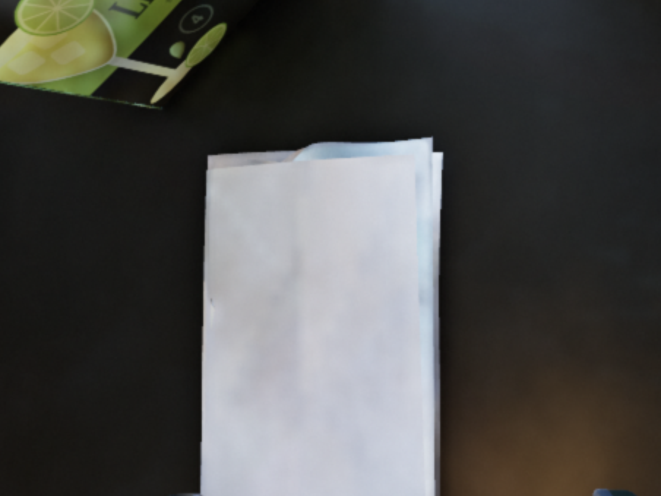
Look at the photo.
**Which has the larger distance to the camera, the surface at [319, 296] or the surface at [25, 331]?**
The surface at [25, 331].

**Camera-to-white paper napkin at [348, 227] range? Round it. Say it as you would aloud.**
Twenty-one centimetres.

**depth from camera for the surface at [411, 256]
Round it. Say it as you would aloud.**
Twenty-one centimetres.

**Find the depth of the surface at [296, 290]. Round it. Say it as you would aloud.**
Twenty-two centimetres.

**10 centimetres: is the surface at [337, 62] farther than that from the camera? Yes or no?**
Yes.

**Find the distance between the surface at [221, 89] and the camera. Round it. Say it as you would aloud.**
Twenty-four centimetres.

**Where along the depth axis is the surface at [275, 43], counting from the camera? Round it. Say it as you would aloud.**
Twenty-three centimetres.

